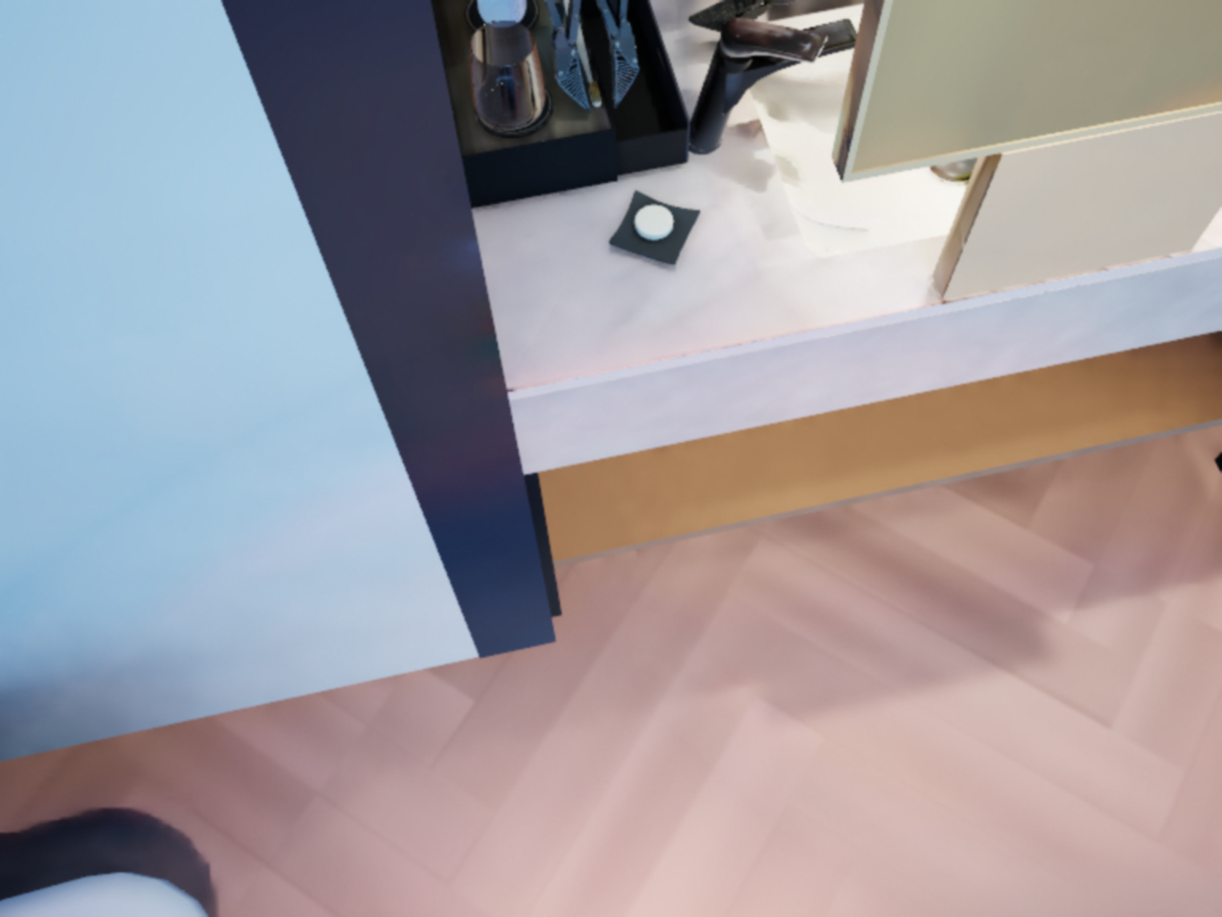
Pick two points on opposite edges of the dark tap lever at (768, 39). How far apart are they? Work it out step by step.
Actual size ≈ 11.2 cm
Edges: (721, 35), (825, 44)
Size in the image = √((825 - 721)² + (44 - 35)²) = 104 px
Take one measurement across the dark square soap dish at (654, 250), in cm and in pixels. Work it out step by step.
Actual size ≈ 7.7 cm
Edges: (623, 217), (687, 238)
Size in the image = √((687 - 623)² + (238 - 217)²) = 67 px
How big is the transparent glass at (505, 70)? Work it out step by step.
Actual size ≈ 11.3 cm
Edges: (499, 20), (513, 130)
Size in the image = √((513 - 499)² + (130 - 20)²) = 111 px
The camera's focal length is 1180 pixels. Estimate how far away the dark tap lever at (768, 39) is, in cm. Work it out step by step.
Distance from the camera = focal length · actual size / size in the image = 1180 · 11.2 / 104 = 127.1 cm
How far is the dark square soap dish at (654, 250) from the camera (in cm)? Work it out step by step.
Distance from the camera = focal length · actual size / size in the image = 1180 · 7.7 / 67 = 135.6 cm
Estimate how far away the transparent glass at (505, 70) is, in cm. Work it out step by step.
Distance from the camera = focal length · actual size / size in the image = 1180 · 11.3 / 111 = 120.1 cm
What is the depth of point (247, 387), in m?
1.11
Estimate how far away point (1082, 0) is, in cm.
93.1
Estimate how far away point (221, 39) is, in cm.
76.1
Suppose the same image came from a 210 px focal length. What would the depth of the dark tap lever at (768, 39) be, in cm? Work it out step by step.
Distance from the camera = focal length · actual size / size in the image = 210 · 11.2 / 104 = 22.6 cm
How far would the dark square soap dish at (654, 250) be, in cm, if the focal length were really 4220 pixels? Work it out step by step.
Distance from the camera = focal length · actual size / size in the image = 4220 · 7.7 / 67 = 485.0 cm
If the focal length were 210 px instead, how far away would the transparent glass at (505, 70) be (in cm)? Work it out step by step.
Distance from the camera = focal length · actual size / size in the image = 210 · 11.3 / 111 = 21.4 cm
